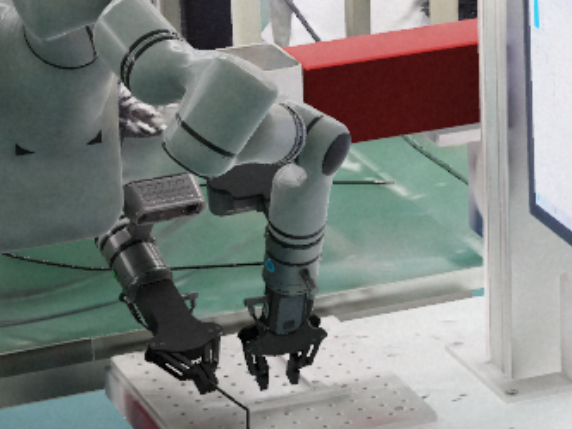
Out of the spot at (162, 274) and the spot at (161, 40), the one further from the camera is the spot at (162, 274).
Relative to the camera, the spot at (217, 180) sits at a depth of 10.3 feet.
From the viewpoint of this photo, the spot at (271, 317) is 10.4 feet away.
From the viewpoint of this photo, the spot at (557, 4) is 10.4 feet away.
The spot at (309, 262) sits 10.2 feet from the camera.
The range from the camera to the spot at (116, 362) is 11.5 feet.
